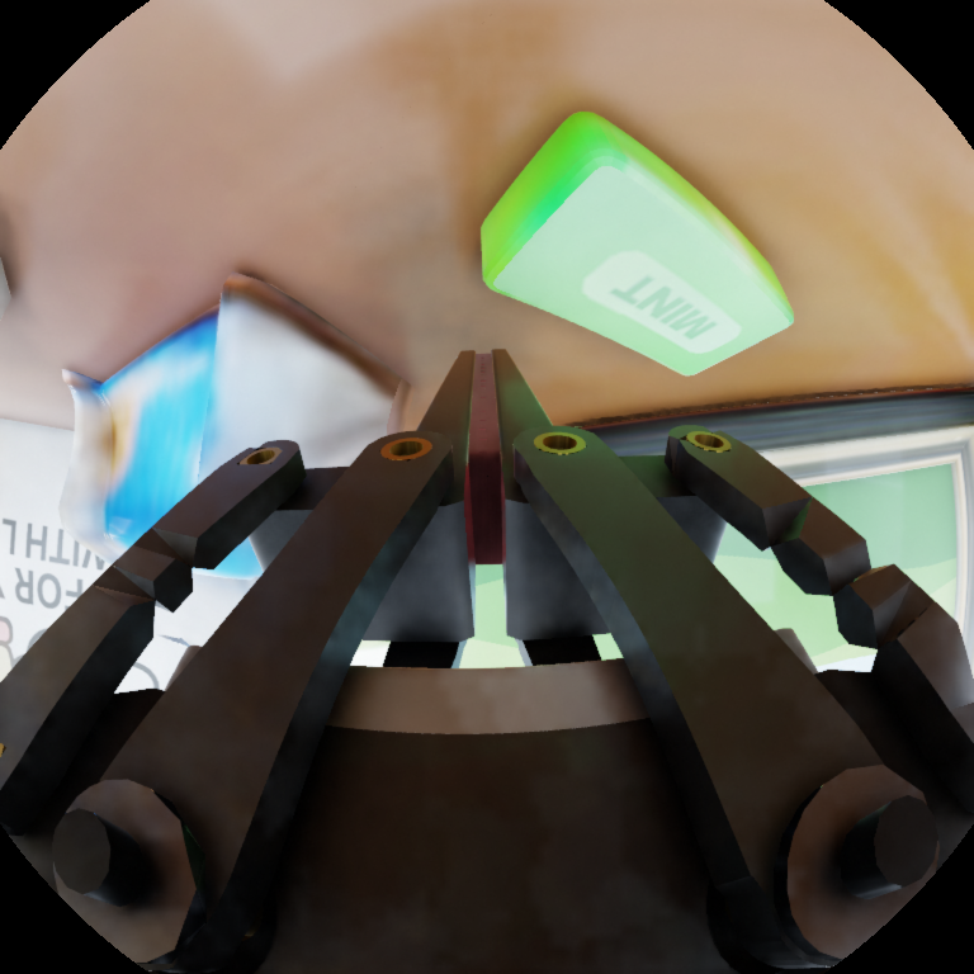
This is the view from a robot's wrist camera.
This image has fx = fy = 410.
(1) In the wrist camera, up or down from the end effector centerline, how far is the spot at [99, 433]? Answer in cm.
Solution: 0.9 down
(2) Would moving the gripper 3 cm in its pointing direction leave it still before the spot at [883, 337]? True or false?
Solution: False
(3) Gripper needs to go left or right to reach the spot at [883, 337]?
Solution: right
(4) how do i move the hand so it points straight at the spot at [175, 334], left/right and up/down
Answer in cm.
Solution: 11.3 left and 2.7 up
(5) Left or right: where is the spot at [99, 433] relative to the jaws?
Solution: left
